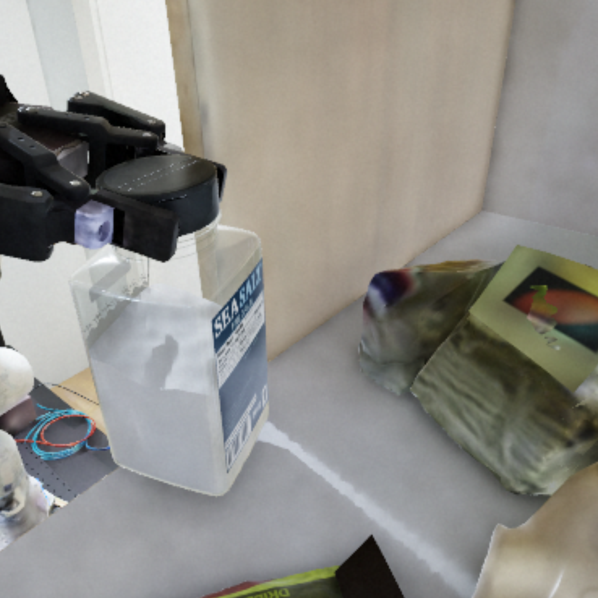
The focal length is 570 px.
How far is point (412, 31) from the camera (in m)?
0.422
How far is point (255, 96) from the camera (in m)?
0.331
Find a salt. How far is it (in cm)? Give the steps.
Position in the image: (172, 425)
Opposite edges: (94, 385), (265, 342)
Span in the image = sqrt((265 - 94)^2 + (385 - 342)^2) = 176 px
True span ≈ 9.4 cm
Distance = focal length * true span / span in the image = 570 * 9.4 / 176 = 30.4 cm
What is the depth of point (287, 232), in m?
0.395
